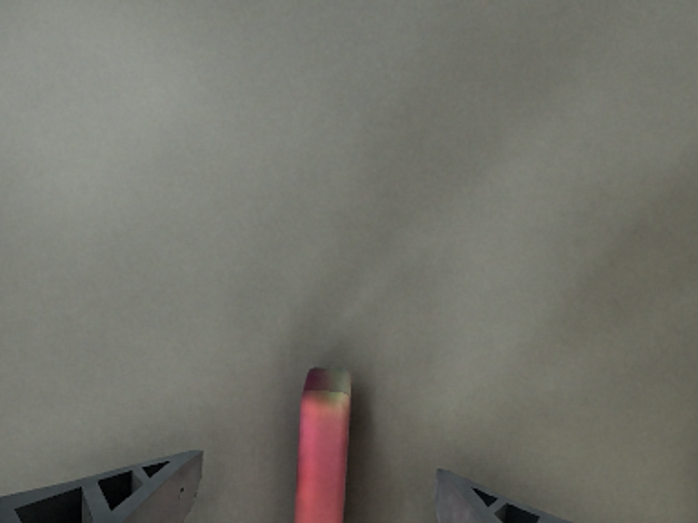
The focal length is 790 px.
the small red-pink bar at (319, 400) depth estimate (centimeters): 11.4
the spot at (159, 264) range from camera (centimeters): 12.3
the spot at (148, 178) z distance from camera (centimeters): 12.2
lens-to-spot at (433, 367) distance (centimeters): 12.6
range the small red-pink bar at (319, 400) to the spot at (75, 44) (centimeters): 6.6
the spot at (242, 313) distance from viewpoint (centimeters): 12.5
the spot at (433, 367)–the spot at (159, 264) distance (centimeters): 4.6
